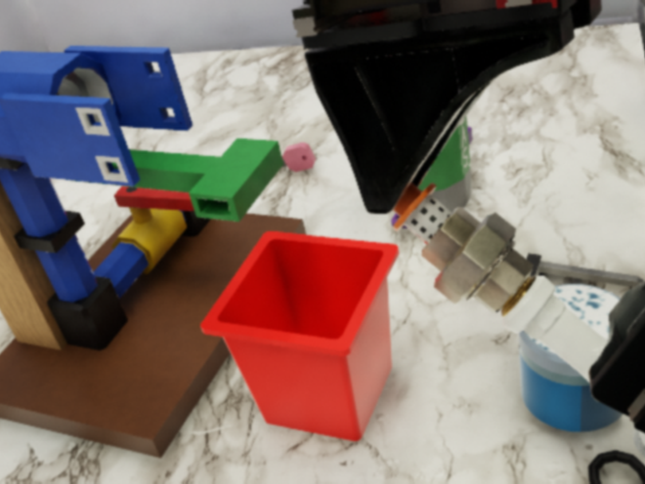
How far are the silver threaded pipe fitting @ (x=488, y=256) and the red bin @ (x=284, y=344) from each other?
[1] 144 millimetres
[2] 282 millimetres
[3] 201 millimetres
[1] 144 millimetres
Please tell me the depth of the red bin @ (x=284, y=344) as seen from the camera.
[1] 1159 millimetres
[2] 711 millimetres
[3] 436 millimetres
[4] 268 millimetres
[3] 436 millimetres
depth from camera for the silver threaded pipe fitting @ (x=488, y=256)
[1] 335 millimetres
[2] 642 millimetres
[1] 335 millimetres
